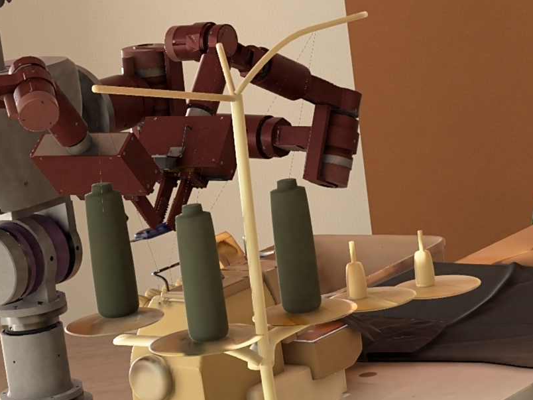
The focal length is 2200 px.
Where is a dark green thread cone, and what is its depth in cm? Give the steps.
Location: (202, 323)
Edges: (191, 203), (210, 341)
Apparent size = √((210 − 191)² + (341 − 203)²) = 139 px
Actual size ≈ 16.7 cm
Depth = focal length × actual size / apparent size = 2200 × 16.7 / 139 = 264.3 cm
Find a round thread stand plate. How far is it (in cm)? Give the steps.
Location: (91, 327)
Edges: (65, 328), (163, 316)
Apparent size = √((163 − 65)² + (328 − 316)²) = 99 px
Actual size ≈ 12.5 cm
Depth = focal length × actual size / apparent size = 2200 × 12.5 / 99 = 277.8 cm
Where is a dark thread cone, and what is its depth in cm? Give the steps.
Location: (297, 267)
Edges: (286, 178), (302, 313)
Apparent size = √((302 − 286)² + (313 − 178)²) = 136 px
Actual size ≈ 16.9 cm
Depth = focal length × actual size / apparent size = 2200 × 16.9 / 136 = 273.4 cm
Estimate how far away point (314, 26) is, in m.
2.767
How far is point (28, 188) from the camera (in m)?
3.394
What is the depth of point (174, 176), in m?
3.195
